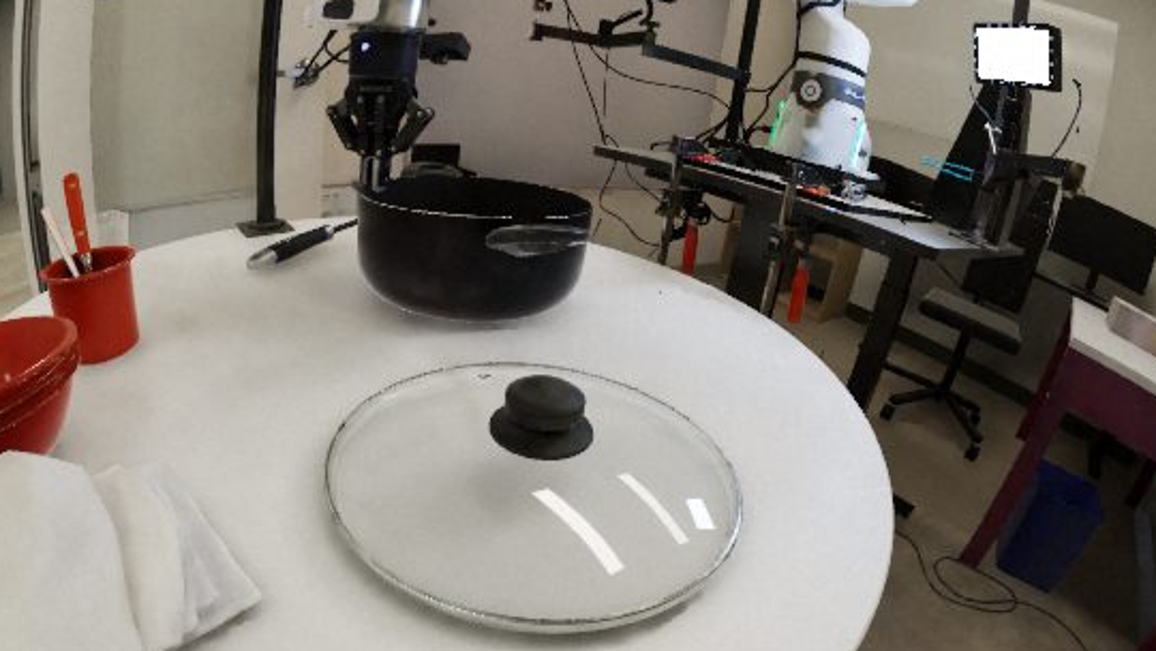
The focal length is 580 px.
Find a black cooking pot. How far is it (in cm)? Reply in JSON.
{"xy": [480, 249], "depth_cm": 47.4}
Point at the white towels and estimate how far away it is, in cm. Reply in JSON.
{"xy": [13, 562], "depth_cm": 15.5}
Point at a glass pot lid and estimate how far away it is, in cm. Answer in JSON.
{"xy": [540, 465], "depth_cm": 29.8}
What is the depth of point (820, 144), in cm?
74.6
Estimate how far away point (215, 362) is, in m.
0.402
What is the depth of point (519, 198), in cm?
67.4
